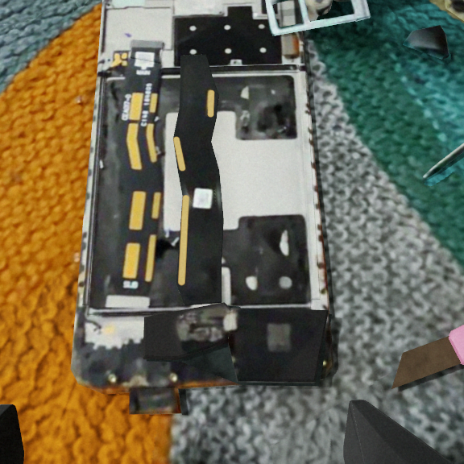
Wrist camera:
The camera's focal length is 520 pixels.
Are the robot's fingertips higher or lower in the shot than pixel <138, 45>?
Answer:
lower
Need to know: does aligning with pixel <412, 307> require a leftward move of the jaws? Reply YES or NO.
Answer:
NO
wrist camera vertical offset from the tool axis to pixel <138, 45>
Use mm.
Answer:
up by 65 mm
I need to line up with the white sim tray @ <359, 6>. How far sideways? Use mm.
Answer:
right by 58 mm
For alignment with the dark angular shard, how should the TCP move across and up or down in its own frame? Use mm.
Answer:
right by 86 mm, up by 64 mm
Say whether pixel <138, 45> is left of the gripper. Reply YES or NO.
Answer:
YES
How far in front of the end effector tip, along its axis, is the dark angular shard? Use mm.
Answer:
107 mm
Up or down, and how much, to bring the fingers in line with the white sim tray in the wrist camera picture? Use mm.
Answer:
up by 77 mm
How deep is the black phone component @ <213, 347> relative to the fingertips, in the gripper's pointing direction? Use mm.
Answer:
37 mm
